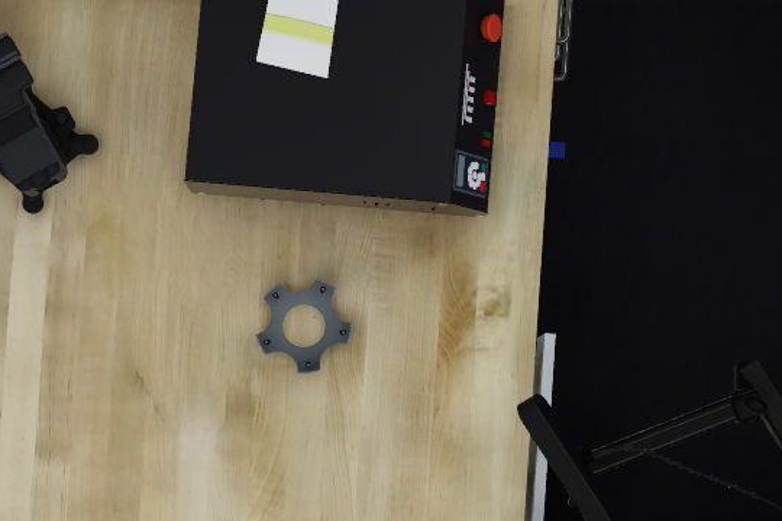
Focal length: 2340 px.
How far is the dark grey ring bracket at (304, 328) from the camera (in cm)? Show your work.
Real size ≈ 9.9 cm
Endpoints: (304, 291), (304, 373)
Size in the image = 373 - 291 = 82 px
Distance = focal length × real size / size in the image = 2340 × 9.9 / 82 = 282.5 cm
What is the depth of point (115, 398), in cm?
276.5
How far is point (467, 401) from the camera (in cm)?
275.9
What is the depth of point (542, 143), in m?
2.781
